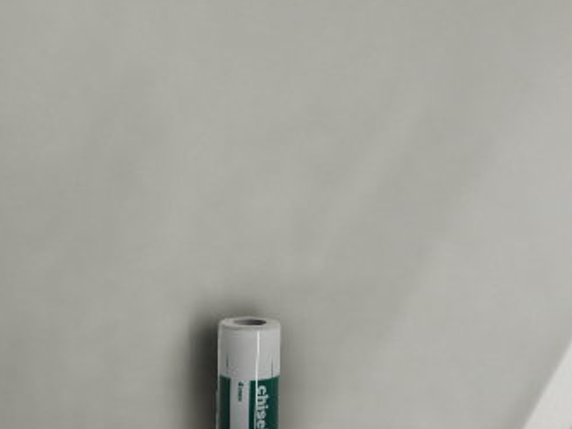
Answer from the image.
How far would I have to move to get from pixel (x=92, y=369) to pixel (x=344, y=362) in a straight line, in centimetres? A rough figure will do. 8 cm
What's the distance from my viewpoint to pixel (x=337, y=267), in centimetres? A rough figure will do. 19 cm
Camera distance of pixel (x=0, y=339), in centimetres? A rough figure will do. 19 cm
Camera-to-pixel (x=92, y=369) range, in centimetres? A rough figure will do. 19 cm
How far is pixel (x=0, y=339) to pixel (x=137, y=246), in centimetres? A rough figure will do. 5 cm
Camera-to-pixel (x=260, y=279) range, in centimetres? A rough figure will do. 19 cm
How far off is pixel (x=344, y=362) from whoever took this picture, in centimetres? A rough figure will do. 19 cm
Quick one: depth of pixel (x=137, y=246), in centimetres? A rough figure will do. 19 cm
